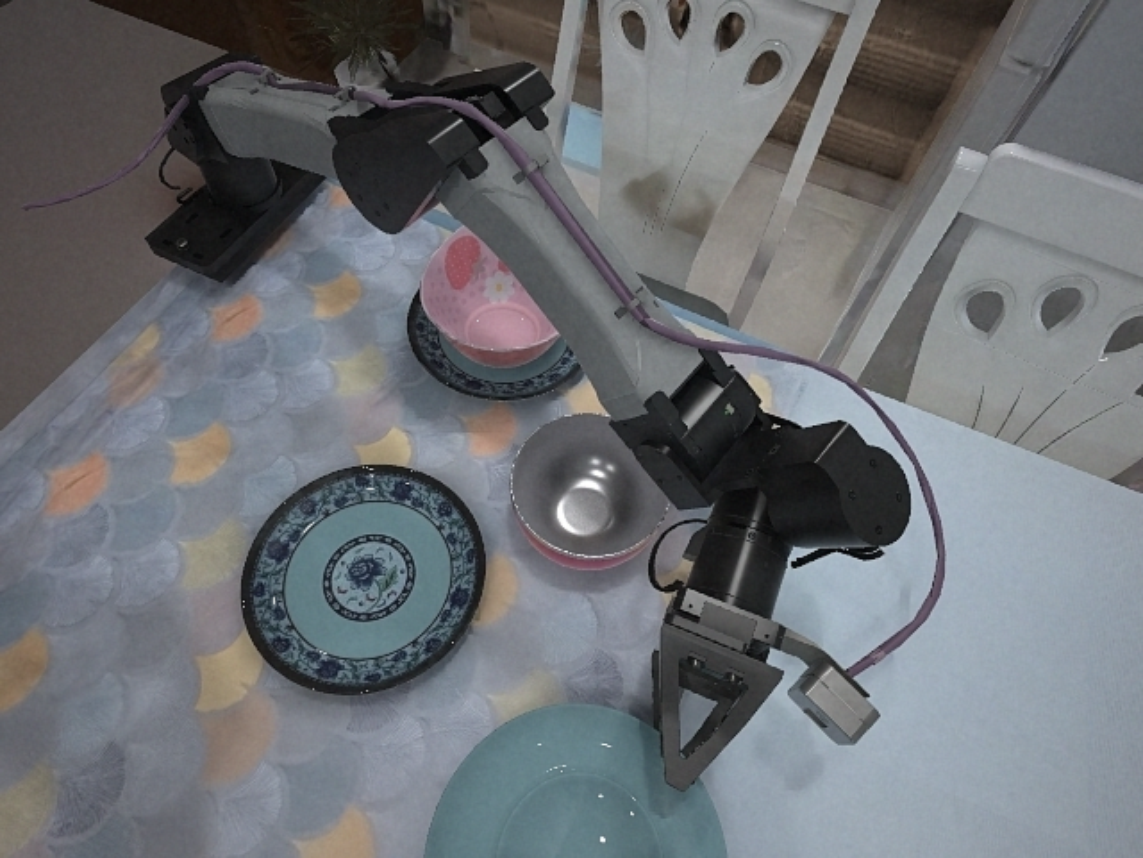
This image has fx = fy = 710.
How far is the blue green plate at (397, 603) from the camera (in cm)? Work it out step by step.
Real span ≈ 18.0 cm
Opposite edges: (241, 580), (485, 580)
Span in the image = 485 - 241 = 244 px
Distance = focal length * real span / span in the image = 710 * 18.0 / 244 = 52.4 cm
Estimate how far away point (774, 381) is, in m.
0.671
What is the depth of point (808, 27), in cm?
85.9
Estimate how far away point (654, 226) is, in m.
1.085
